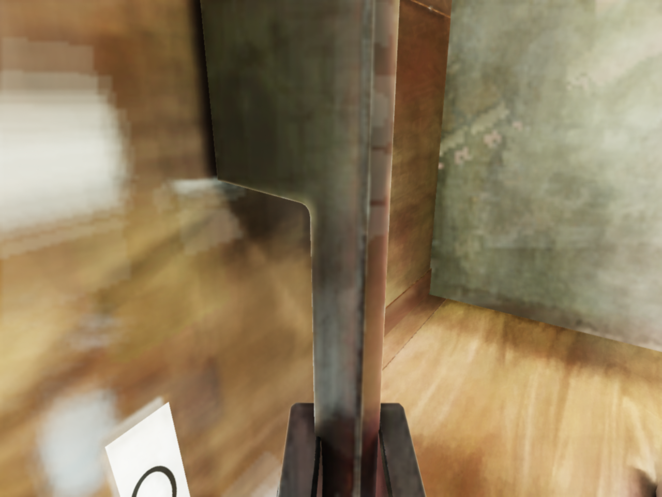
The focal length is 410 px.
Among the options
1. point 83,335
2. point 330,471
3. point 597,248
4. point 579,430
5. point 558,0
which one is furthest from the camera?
point 597,248

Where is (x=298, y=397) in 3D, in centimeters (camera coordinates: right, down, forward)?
(-1.0, 4.5, 12.4)

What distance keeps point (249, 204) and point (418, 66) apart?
54.6 centimetres

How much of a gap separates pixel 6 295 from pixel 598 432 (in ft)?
1.85

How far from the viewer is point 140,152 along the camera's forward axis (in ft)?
0.22

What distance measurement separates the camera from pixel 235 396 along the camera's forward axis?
0.327ft

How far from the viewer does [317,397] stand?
0.08 meters

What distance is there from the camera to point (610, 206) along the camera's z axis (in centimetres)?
67.7

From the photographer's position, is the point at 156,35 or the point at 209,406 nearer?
the point at 156,35

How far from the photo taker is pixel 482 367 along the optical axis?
1.873 ft

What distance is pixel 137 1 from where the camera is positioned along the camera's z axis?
0.207ft

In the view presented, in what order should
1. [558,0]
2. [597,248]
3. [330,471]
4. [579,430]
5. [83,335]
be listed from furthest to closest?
[597,248]
[558,0]
[579,430]
[330,471]
[83,335]

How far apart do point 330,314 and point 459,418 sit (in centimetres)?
47.2

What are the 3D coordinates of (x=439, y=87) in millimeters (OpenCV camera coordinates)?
(169, -249, 640)

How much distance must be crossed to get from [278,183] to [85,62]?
0.107 ft

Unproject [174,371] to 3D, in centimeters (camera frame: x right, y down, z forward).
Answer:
(-3.1, 2.5, 8.3)

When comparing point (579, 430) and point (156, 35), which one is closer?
point (156, 35)

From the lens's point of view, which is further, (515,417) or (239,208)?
(515,417)

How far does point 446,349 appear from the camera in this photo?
613 mm

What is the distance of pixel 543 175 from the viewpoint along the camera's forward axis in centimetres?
71.8

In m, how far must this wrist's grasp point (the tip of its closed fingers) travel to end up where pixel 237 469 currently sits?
0.03

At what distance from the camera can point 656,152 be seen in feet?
2.05

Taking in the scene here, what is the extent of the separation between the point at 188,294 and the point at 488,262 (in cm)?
80.9

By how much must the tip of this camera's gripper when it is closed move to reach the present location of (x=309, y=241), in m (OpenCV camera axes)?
(-0.009, -0.047, 0.014)

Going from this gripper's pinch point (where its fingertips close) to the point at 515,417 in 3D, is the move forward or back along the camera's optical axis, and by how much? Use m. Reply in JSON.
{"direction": "forward", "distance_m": 0.382}

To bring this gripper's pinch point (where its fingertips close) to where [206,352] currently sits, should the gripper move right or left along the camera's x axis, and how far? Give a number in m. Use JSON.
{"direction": "left", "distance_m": 0.030}

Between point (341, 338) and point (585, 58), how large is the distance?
75.6 cm
